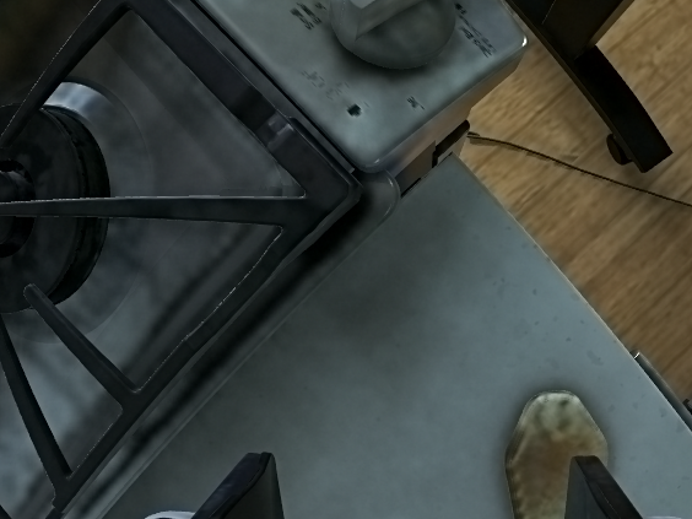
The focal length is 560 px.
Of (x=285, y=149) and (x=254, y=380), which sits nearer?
(x=285, y=149)

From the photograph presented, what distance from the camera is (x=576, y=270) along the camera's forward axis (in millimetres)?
1092

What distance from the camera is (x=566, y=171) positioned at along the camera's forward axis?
1086 mm

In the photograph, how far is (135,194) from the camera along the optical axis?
295 mm

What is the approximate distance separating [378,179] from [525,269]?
7.7 centimetres

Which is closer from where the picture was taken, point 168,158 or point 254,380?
point 254,380

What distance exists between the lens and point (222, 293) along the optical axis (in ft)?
0.84

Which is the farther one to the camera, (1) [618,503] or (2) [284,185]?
(2) [284,185]

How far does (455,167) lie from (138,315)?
0.19 meters

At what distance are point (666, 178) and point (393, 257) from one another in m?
1.06

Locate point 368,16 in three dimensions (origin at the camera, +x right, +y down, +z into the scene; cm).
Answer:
(0.6, -9.4, 20.2)

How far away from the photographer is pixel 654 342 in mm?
1069

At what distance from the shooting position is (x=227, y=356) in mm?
250

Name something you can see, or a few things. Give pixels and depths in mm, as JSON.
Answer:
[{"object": "range knob", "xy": [382, 28], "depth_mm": 213}, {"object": "wooden spoon", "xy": [544, 468], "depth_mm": 235}]

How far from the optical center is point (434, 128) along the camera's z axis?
0.24 meters

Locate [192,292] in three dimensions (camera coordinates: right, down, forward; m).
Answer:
(-0.082, 0.016, 0.289)

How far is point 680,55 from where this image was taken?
1.03m

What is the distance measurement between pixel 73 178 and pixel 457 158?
0.19 meters
